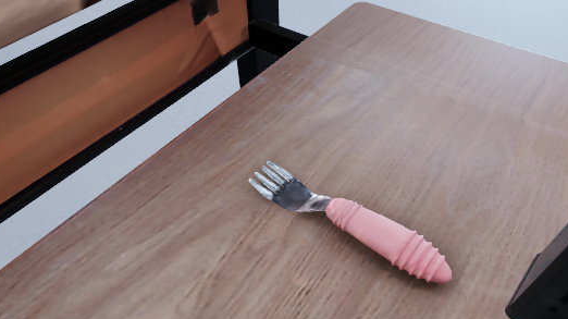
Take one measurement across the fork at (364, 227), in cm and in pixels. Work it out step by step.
Real span ≈ 12.2 cm
Edges: (273, 179), (451, 273)
Apparent span = sqrt((451 - 273)^2 + (273 - 179)^2) = 201 px
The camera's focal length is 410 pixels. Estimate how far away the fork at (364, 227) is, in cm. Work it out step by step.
Depth = focal length * real span / apparent span = 410 * 12.2 / 201 = 24.9 cm
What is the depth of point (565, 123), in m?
0.302
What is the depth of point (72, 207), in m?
1.087
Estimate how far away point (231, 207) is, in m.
0.260
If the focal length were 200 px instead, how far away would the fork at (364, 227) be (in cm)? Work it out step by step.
Depth = focal length * real span / apparent span = 200 * 12.2 / 201 = 12.1 cm
